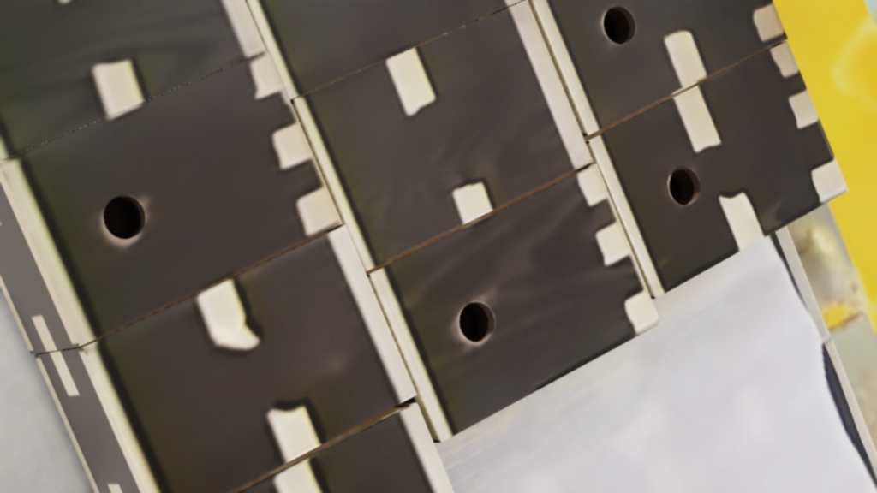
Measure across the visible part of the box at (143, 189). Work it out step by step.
Actual size ≈ 13.3 cm
Endpoints: (112, 115), (188, 295)
Apparent size = √((188 − 112)² + (295 − 115)²) = 195 px
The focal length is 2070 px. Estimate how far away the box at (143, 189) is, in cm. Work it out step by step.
Depth = focal length × actual size / apparent size = 2070 × 13.3 / 195 = 141.2 cm
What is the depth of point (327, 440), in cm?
145.6
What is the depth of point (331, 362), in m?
1.463
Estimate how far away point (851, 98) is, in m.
2.178
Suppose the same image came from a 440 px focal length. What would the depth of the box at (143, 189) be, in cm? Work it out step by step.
Depth = focal length × actual size / apparent size = 440 × 13.3 / 195 = 30.0 cm
